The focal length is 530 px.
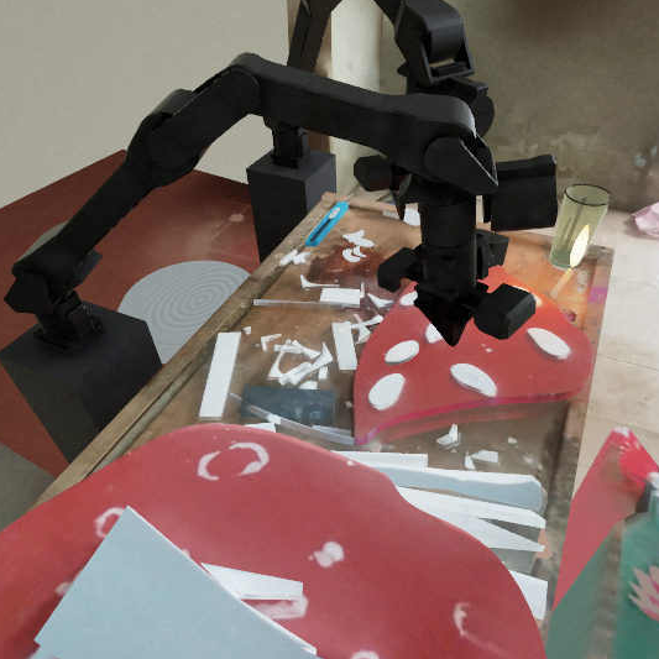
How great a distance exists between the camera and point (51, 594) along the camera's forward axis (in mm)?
399

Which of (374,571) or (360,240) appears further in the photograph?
(360,240)

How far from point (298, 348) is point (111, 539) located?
0.348 m

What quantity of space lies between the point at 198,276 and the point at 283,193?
0.256 m

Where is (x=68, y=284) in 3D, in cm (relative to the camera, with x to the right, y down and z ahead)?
(-30.7, -5.0, 64.3)

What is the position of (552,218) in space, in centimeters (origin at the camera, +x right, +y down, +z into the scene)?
(21.2, -10.4, 50.5)

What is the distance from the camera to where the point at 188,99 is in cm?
52.5

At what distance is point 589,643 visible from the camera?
49.4 cm

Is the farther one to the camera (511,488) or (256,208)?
(256,208)

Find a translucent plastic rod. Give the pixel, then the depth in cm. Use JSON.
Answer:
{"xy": [257, 412], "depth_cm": 60.7}

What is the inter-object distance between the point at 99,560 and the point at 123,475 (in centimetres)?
9.4

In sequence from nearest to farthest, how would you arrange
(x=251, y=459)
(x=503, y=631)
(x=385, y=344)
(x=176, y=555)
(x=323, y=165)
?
(x=503, y=631)
(x=176, y=555)
(x=251, y=459)
(x=385, y=344)
(x=323, y=165)

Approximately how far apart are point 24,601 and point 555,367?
58.8 centimetres

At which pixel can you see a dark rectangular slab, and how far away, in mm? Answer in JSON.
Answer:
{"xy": [294, 399], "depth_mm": 631}

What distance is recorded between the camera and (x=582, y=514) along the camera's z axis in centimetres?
69.8

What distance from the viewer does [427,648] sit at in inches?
14.01

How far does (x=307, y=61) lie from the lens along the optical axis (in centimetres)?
96.7

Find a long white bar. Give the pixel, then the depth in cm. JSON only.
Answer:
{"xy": [224, 360], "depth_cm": 69.3}

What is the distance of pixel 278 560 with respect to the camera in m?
0.412

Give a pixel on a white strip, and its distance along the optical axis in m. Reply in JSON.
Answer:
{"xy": [517, 491], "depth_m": 0.514}

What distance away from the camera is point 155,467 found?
0.487 meters
